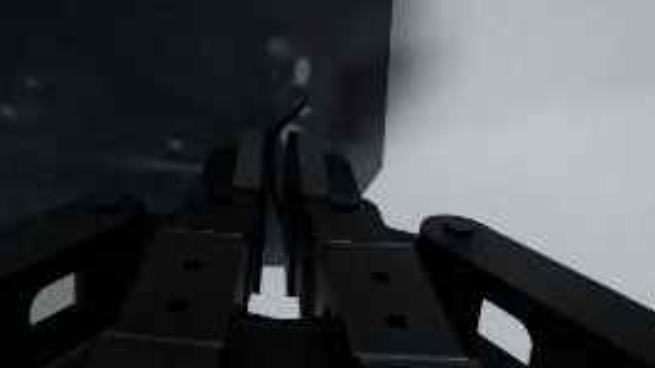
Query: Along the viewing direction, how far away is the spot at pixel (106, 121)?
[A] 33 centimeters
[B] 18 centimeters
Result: [B]
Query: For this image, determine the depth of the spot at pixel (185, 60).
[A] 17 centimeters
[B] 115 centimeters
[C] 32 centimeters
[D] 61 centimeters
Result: [A]
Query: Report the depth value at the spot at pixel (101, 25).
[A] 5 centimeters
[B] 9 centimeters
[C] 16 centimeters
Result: [C]
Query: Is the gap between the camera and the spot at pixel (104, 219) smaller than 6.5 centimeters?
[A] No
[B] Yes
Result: [A]
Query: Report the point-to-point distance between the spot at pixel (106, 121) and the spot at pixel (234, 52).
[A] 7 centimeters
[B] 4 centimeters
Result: [B]
